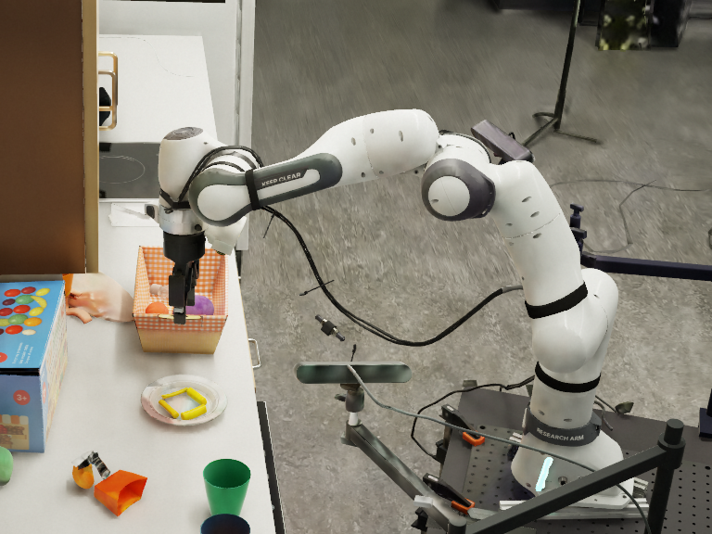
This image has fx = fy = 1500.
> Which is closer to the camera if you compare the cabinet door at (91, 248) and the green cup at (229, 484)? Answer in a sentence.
Of the cabinet door at (91, 248) and the green cup at (229, 484), the shallower in depth is the cabinet door.
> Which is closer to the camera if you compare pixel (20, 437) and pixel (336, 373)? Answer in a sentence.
Of pixel (20, 437) and pixel (336, 373), the shallower in depth is pixel (336, 373).
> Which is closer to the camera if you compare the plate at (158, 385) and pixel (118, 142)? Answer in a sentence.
Of the plate at (158, 385) and pixel (118, 142), the shallower in depth is the plate at (158, 385).
